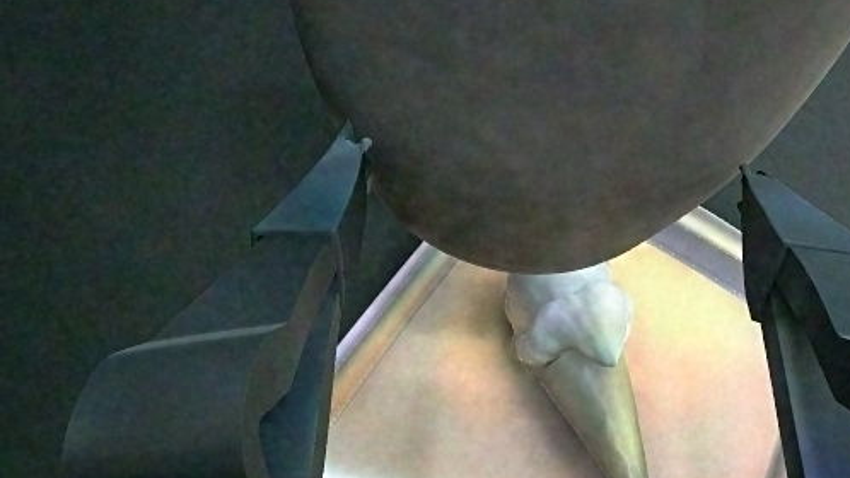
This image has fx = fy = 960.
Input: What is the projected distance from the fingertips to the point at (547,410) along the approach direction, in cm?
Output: 6.1
